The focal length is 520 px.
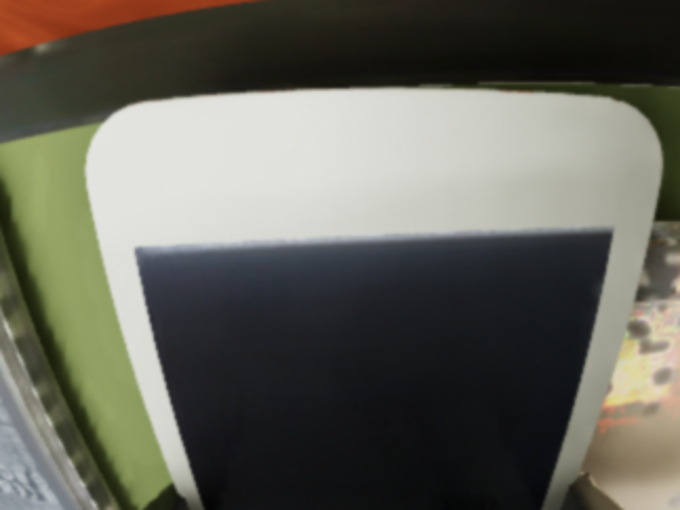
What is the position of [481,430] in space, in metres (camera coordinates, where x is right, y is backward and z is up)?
(0.022, -0.076, -0.027)

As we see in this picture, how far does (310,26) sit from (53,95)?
4.8cm

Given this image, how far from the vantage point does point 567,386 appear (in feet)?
0.24

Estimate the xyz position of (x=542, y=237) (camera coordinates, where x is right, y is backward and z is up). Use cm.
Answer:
(2.5, -6.2, 0.2)

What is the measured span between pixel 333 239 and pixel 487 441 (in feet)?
0.14

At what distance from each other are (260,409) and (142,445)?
54mm

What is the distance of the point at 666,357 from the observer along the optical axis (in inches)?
3.32

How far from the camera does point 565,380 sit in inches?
2.83

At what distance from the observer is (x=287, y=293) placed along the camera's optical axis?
6.6 cm

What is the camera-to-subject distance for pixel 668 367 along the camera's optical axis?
85mm

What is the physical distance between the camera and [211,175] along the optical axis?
5.9 centimetres

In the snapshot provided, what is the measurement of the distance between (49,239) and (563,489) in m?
0.11

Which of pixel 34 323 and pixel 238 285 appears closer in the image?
pixel 238 285

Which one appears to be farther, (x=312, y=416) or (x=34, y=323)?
(x=34, y=323)

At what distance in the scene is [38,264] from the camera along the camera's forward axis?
0.09 metres

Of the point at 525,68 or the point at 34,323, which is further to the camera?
the point at 34,323

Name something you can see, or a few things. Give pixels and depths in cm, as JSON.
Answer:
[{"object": "white phone", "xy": [308, 374], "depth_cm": 7.2}]

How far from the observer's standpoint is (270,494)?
0.08 metres
